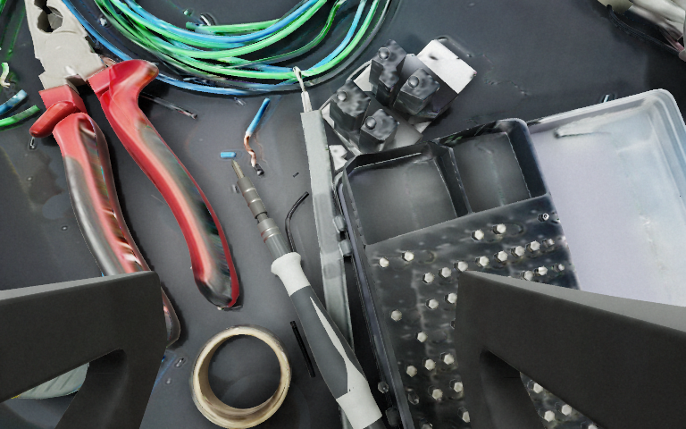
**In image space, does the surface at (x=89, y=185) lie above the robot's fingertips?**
Yes.

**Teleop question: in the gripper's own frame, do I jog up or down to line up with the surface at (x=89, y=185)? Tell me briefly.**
Go down.

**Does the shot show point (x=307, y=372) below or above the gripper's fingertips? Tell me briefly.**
Point (x=307, y=372) appears below the gripper's fingertips in the shot.

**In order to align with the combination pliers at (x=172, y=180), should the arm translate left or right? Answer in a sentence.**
The combination pliers at (x=172, y=180) are positioned to the gripper's left.

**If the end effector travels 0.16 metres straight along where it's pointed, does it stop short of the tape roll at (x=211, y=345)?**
no

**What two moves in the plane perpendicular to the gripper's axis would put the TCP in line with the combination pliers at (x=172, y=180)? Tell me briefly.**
Shift 0.075 metres left and 0.016 metres down.

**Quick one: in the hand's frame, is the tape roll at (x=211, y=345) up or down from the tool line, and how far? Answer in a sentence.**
The end-effector-frame vertical offset from the gripper line to the tape roll at (x=211, y=345) comes out to 0.085 metres down.

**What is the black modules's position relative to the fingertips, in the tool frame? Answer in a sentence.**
The arm brings its fingertips to the black modules by translating the gripper 0.021 metres right, 0.016 metres up and 0.171 metres forward.

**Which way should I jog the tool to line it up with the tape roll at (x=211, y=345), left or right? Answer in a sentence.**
For alignment with the tape roll at (x=211, y=345), the direction of travel is left.

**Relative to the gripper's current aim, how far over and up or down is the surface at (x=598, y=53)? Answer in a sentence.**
Aligning the claw with the surface at (x=598, y=53) in the gripper frame takes 0.155 metres right and 0.041 metres up.

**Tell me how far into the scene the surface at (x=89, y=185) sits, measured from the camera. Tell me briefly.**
The depth of the surface at (x=89, y=185) is 0.219 metres.

